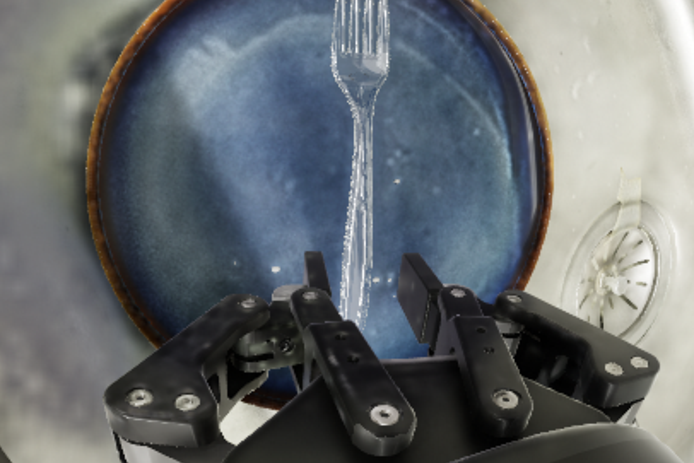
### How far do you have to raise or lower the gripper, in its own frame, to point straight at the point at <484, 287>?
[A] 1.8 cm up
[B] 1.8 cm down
B

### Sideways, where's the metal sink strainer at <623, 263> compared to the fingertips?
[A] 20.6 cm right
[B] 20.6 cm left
A

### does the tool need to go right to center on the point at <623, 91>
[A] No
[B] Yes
B

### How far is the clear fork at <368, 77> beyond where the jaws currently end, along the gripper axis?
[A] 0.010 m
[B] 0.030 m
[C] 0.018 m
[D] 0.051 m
B

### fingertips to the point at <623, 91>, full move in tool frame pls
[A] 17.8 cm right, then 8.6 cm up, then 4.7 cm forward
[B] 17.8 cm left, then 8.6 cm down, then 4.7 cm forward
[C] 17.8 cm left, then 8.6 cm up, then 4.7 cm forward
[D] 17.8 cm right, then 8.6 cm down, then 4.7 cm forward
A

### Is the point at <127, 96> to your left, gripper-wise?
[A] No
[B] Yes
B

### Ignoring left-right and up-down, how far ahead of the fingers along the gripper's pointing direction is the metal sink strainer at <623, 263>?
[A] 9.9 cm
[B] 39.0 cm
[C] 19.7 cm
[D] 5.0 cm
D

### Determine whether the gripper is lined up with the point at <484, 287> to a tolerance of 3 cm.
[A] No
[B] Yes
A

